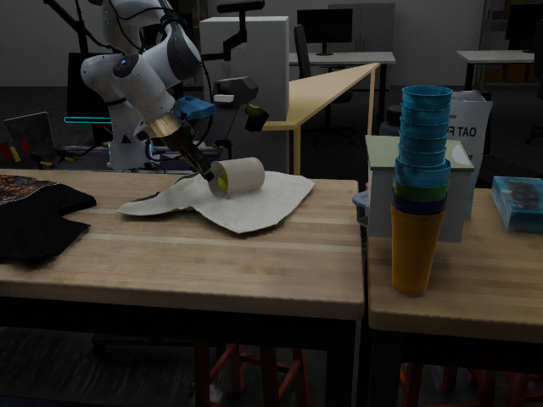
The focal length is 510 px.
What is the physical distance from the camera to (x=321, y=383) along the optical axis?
2027 mm

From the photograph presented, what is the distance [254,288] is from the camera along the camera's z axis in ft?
2.993

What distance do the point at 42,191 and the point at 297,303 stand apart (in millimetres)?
786

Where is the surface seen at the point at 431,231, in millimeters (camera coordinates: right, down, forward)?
(259, 45, 824)

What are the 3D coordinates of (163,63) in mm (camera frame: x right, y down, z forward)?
(-241, -313, 1135)

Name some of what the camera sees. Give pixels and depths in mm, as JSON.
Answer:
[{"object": "beige cup", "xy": [244, 181], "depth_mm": 1259}, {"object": "white cloth", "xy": [268, 207], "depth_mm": 1233}, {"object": "tall orange cup", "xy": [416, 271], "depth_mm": 858}, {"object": "blue cup", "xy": [444, 174], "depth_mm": 786}]

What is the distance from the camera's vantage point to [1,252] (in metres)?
1.020

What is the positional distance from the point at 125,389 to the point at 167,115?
4.425ft

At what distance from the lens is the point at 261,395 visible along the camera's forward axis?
6.491 feet

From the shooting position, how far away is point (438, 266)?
97.3 centimetres

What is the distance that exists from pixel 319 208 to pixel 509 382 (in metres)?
1.318

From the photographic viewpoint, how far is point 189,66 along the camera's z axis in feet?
3.744

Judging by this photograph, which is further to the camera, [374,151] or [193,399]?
[193,399]

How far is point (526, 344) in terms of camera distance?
0.839 m

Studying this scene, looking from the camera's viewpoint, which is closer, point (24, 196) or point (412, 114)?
point (412, 114)

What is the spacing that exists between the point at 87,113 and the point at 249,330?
143.8 centimetres

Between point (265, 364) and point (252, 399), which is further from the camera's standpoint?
point (252, 399)

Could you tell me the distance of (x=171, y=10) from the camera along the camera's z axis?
3.905 feet
